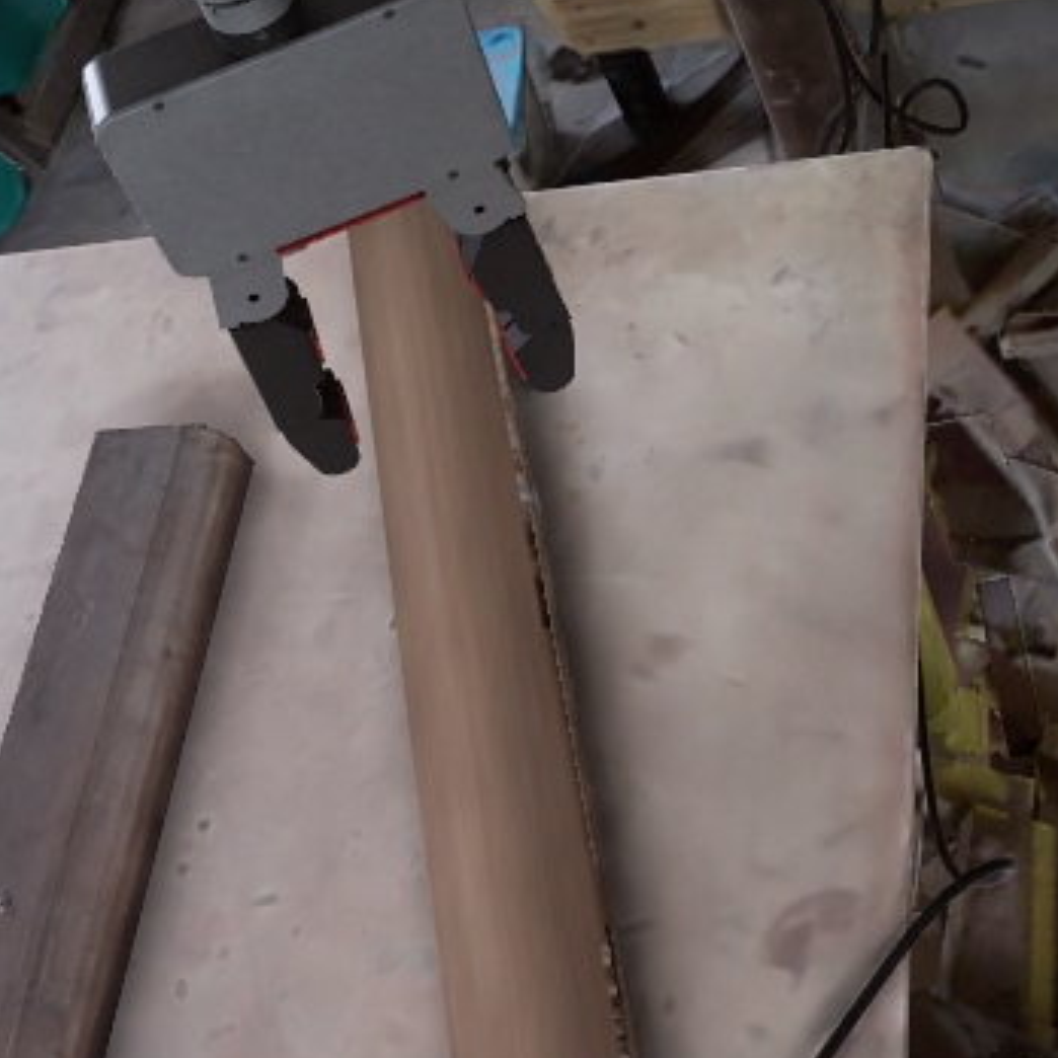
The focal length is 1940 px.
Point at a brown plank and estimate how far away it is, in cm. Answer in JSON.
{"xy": [521, 1010], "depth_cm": 100.5}
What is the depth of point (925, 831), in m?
1.659
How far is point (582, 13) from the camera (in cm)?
216.4
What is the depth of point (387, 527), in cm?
120.8
